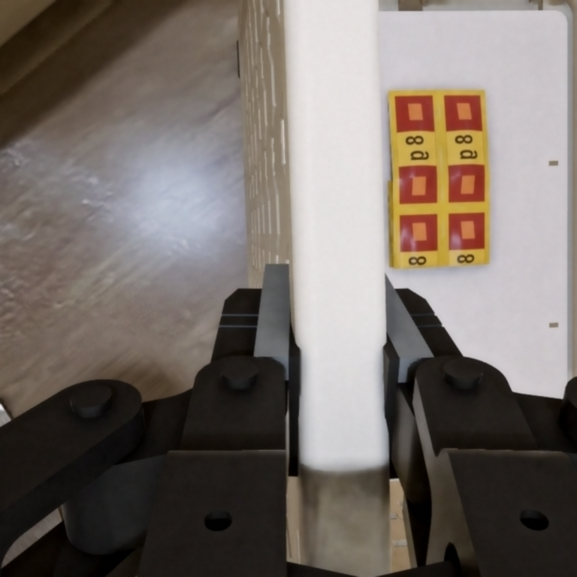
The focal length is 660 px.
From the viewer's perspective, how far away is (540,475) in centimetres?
6.3

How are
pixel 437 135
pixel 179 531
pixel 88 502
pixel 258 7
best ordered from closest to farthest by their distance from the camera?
pixel 179 531 → pixel 88 502 → pixel 258 7 → pixel 437 135

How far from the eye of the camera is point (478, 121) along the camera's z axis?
526 mm

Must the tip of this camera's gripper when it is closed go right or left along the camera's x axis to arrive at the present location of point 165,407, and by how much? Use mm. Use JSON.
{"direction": "left", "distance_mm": 24}

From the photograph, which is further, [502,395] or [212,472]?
[502,395]

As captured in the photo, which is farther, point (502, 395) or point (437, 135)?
point (437, 135)

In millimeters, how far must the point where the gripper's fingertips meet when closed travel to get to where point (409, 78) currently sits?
447

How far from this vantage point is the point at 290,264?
0.101 m

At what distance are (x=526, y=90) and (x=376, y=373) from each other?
0.507 m

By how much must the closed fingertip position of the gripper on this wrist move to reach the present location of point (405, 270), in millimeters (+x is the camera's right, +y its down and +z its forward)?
(88, -21, 414)

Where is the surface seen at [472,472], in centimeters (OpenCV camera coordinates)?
(1.8, 1.8, 6.4)

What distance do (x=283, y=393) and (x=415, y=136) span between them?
0.462 meters

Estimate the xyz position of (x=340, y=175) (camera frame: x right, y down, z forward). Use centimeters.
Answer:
(0.7, -1.6, 9.3)

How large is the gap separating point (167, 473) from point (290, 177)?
0.048 metres

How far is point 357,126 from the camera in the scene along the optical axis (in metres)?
0.093

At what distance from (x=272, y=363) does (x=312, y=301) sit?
1.1 centimetres

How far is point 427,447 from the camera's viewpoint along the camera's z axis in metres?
0.078

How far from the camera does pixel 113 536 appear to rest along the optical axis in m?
0.084

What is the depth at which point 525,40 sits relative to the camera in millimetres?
533

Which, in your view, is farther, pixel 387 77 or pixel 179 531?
pixel 387 77

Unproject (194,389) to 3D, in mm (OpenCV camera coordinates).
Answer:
(-12, 13, 85)

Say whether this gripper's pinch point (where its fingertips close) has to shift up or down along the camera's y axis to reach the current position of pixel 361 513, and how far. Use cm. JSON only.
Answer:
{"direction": "down", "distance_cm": 2.7}

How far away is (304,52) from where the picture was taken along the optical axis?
0.301 feet

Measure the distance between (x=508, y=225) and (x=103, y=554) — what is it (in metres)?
0.512

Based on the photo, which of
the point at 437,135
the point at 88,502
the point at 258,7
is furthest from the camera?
the point at 437,135

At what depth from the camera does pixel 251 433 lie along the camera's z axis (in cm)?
7.7
